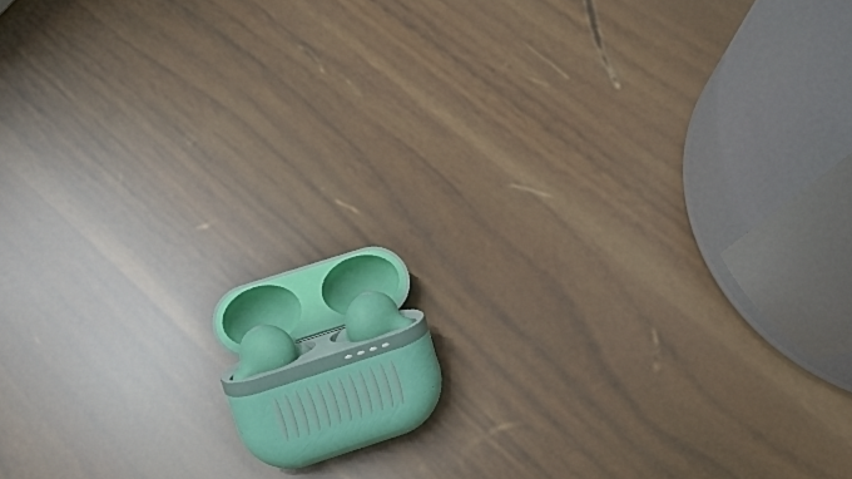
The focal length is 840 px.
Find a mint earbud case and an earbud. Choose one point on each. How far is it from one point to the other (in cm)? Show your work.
Mint earbud case: pixel (296, 409), depth: about 22.9 cm
Earbud: pixel (275, 344), depth: about 22.9 cm
Gap in the image plane: about 1.9 cm
Depth gap = 22.9 - 22.9 = 0.0 cm
Distance = sqrt(gap in the image plane^2 + depth gap^2) = sqrt(1.9^2 + 0.0^2) = 1.9 cm
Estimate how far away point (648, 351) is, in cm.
25.8
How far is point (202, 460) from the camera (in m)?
0.249
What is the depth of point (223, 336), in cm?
24.7
